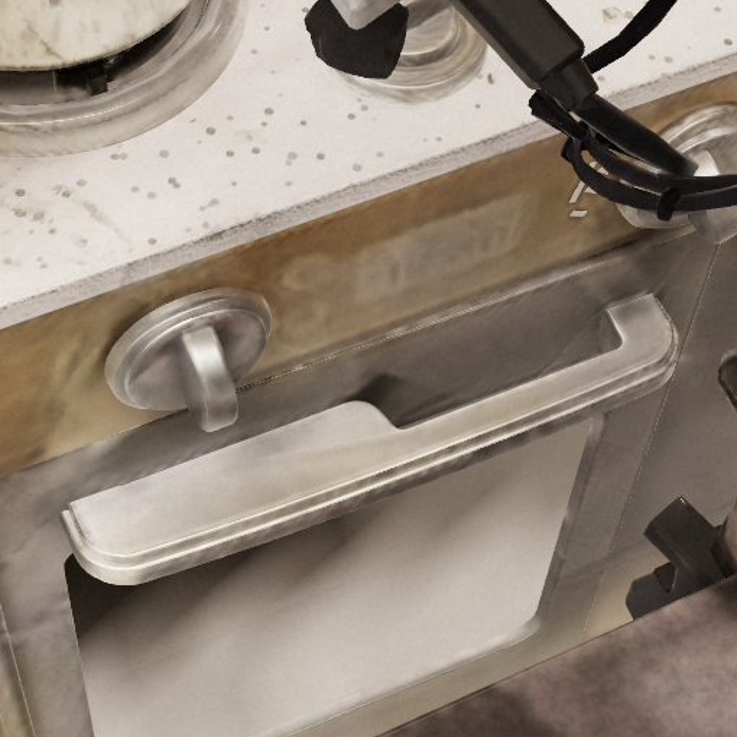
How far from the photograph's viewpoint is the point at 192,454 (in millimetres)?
674

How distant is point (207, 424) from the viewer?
0.594 metres

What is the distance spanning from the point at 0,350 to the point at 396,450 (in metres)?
0.168

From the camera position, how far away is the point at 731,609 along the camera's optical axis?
34.8 cm

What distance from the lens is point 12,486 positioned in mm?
639

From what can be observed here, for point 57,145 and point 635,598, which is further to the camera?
point 57,145

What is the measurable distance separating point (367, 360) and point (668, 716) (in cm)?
35.0

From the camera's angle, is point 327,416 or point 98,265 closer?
point 98,265

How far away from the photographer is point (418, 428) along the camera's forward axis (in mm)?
684

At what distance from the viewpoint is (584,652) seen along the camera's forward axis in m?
0.341

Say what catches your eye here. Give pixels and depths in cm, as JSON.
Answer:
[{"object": "oven knob", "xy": [190, 369], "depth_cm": 58.6}]

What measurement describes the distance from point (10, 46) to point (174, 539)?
188 mm

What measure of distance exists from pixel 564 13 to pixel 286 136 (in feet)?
0.355

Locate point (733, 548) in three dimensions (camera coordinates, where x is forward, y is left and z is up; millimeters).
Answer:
(382, -76, -37)

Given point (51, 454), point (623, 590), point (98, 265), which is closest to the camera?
point (98, 265)

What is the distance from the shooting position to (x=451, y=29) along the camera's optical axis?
0.603 metres

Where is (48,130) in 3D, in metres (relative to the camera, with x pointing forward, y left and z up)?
(0.572, 0.098, 0.073)

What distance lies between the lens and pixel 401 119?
0.595 metres
